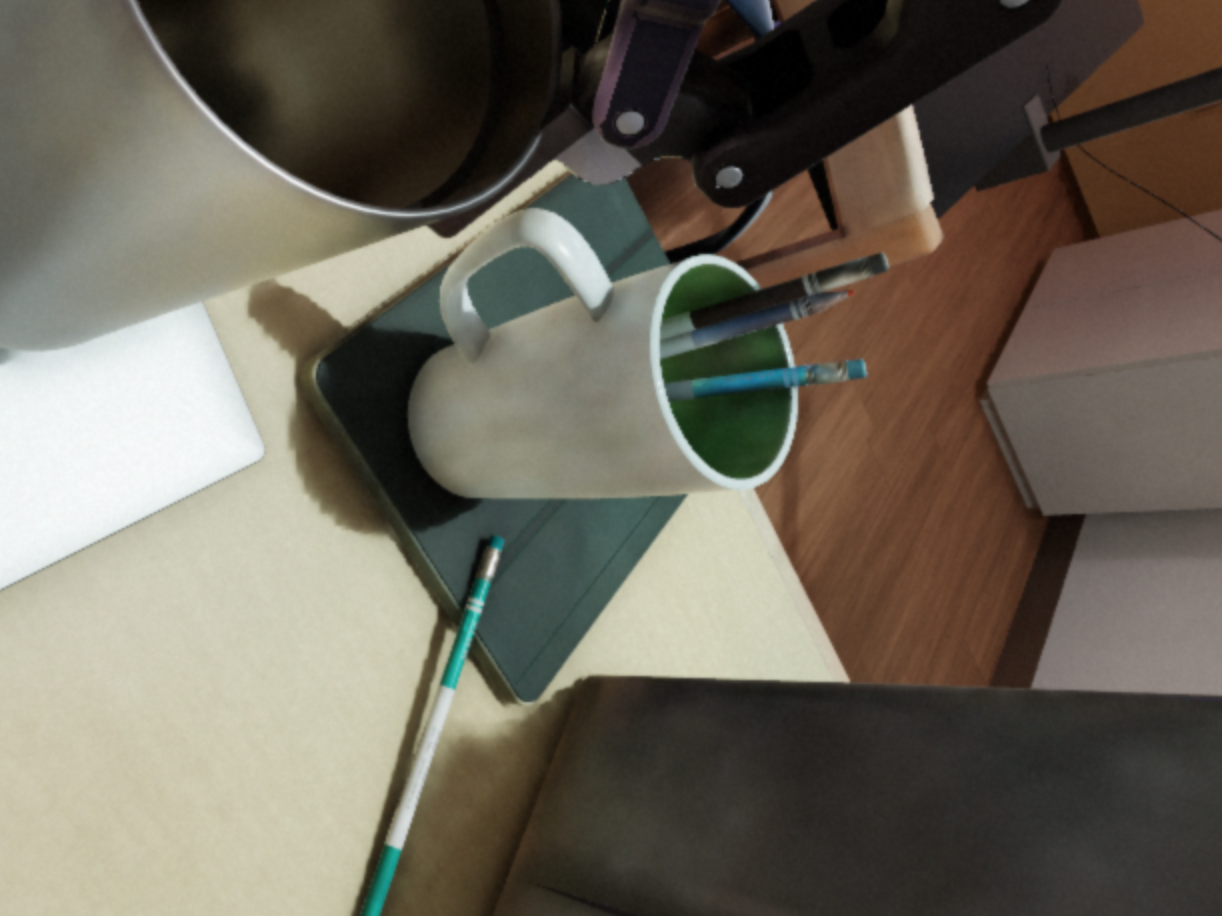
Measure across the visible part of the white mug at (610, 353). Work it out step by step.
Actual span: about 15.2 cm
Endpoints: (436, 353), (792, 353)
Apparent span = 792 - 436 = 356 px
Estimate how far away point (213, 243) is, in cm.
14.9
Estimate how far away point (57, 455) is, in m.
0.311
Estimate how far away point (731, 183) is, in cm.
15.4
